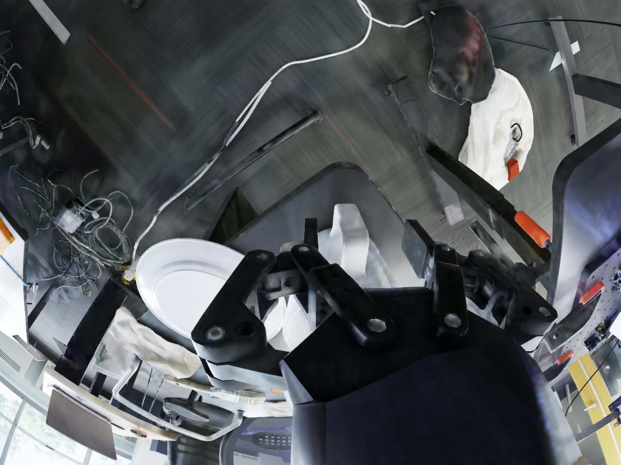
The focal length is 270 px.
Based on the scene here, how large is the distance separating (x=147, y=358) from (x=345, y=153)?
2.717ft

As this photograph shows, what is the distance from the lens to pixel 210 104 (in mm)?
792

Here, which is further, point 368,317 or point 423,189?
point 423,189

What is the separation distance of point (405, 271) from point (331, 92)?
28.05 inches

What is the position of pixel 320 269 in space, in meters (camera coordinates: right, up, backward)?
(0.004, -0.014, -0.100)

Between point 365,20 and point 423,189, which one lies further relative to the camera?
point 423,189

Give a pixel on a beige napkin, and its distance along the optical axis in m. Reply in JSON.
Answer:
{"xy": [138, 345], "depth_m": 0.358}

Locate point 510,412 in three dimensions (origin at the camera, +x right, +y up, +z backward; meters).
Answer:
(0.033, -0.029, -0.028)

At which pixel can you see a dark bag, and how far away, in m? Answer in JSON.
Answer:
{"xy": [452, 50], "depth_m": 0.595}

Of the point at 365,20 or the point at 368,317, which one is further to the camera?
the point at 365,20

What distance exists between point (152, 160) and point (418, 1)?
1116mm

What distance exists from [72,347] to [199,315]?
1189 millimetres

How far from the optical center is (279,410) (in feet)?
1.609

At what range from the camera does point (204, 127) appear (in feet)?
2.744

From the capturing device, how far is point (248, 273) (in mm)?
105

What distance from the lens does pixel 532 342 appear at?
0.076 meters

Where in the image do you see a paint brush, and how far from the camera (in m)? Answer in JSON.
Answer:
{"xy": [238, 395], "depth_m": 0.428}

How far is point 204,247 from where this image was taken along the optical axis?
0.804 feet

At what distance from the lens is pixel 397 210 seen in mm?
1025

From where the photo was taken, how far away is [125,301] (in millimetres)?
1359
